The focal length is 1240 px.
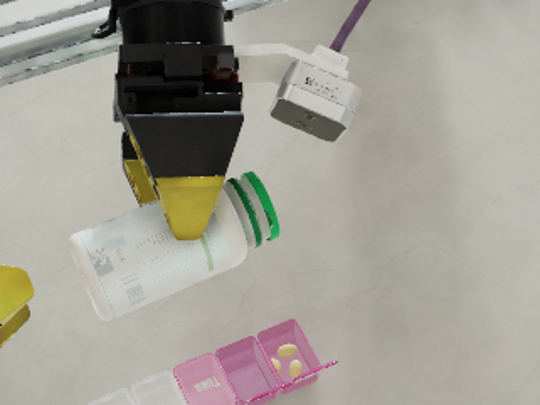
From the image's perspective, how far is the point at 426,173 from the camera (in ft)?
2.851

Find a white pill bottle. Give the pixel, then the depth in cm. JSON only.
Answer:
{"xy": [152, 261], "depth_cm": 63.9}

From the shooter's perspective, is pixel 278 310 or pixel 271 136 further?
pixel 271 136

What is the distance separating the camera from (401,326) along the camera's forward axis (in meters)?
0.806

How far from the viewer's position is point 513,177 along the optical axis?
34.29 inches

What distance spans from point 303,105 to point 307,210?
196 millimetres

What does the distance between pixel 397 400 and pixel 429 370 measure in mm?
30

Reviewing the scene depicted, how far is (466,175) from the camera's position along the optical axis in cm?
87.0

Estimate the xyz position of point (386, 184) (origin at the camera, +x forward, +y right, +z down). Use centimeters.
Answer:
(86.3, 8.0, -1.3)

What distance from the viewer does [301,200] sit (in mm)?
853

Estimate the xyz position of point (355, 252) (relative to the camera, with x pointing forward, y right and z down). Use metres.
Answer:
(0.833, 0.057, 0.034)

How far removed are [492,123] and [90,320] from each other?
1.044ft

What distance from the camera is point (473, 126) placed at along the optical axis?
2.926ft

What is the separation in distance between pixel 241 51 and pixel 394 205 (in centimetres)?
23.0

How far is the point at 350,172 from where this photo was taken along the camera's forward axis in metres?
0.867

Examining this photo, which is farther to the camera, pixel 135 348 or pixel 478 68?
pixel 478 68

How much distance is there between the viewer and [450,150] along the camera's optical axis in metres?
0.880

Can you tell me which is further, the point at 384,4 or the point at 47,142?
the point at 384,4
